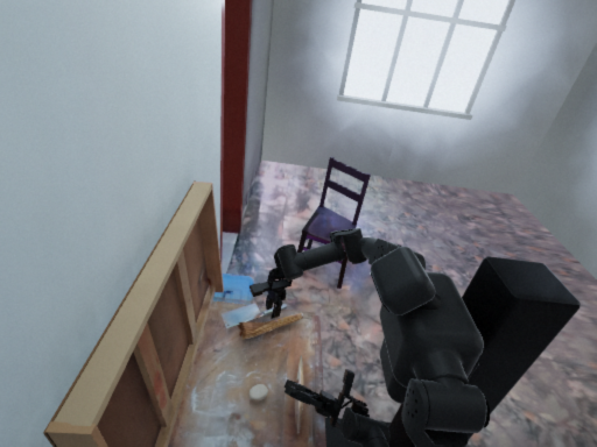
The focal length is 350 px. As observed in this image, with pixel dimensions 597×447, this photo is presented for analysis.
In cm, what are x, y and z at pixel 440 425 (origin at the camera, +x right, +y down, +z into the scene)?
(26.5, 37.8, 65.3)

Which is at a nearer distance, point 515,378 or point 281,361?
point 515,378

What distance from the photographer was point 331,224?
2.701 metres

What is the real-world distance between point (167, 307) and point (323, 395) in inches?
22.29

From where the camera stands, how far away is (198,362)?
4.552 feet

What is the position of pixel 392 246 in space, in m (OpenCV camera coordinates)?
(0.277, 0.067, 1.030)

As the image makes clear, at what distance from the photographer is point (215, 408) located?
1250 millimetres

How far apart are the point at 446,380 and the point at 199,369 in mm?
987

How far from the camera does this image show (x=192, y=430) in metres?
1.179

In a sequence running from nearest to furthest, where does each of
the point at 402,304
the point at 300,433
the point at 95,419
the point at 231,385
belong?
the point at 95,419
the point at 402,304
the point at 300,433
the point at 231,385

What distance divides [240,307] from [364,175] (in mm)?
1393

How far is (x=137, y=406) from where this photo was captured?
907 millimetres

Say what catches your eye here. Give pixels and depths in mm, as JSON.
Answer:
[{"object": "chair", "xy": [324, 217], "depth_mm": 2770}, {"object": "metal cleaver", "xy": [243, 316], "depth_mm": 1609}]

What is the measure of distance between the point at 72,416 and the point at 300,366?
94.1cm

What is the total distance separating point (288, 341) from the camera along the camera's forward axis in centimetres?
153.4

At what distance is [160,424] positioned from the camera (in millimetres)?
1079

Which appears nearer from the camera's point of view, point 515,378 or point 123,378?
point 123,378

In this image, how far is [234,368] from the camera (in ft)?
4.559
